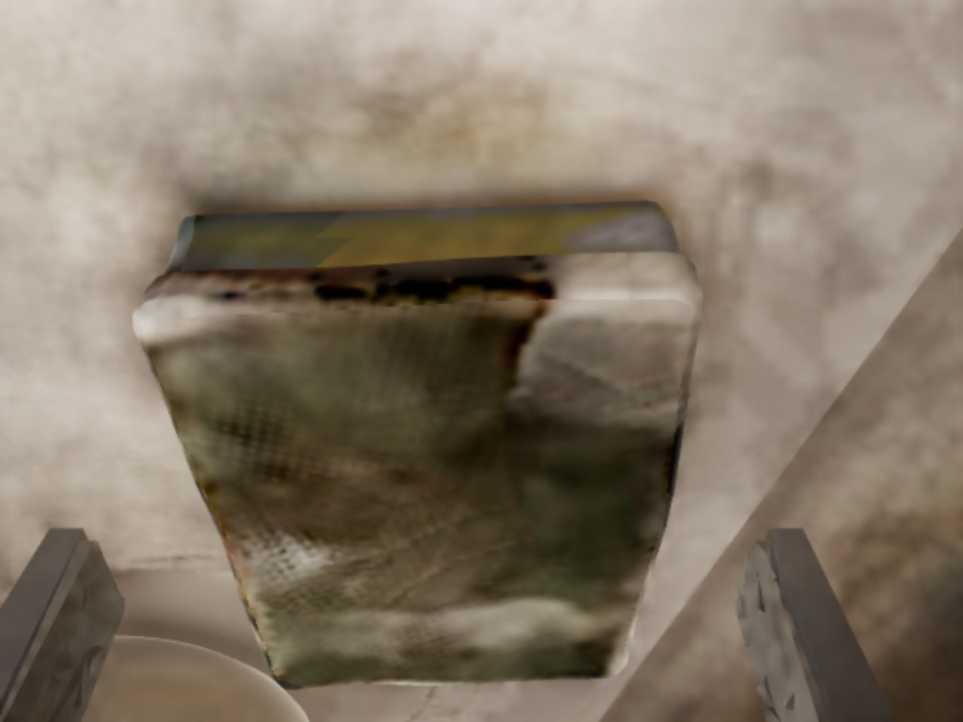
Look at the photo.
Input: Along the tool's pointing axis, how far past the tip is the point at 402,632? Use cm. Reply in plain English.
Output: The approach depth from the fingertips to the point at 402,632 is about 1.1 cm.
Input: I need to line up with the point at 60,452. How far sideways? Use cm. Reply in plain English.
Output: The side-to-side move that centers the gripper on the point at 60,452 is 6.2 cm left.
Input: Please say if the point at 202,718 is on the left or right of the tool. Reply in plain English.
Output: Relative to my fingers, the point at 202,718 is on my left.
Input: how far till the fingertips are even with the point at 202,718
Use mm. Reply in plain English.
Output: The forward distance from the fingertips along the gripper's pointing direction to the point at 202,718 is 11 mm.
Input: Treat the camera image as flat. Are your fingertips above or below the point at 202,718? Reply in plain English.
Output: The fingertips appear above the point at 202,718 in the camera image.
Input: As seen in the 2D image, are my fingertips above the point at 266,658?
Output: Yes.
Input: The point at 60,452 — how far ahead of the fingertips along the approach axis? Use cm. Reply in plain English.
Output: The approach-axis offset between the TCP and the point at 60,452 is 2.8 cm.
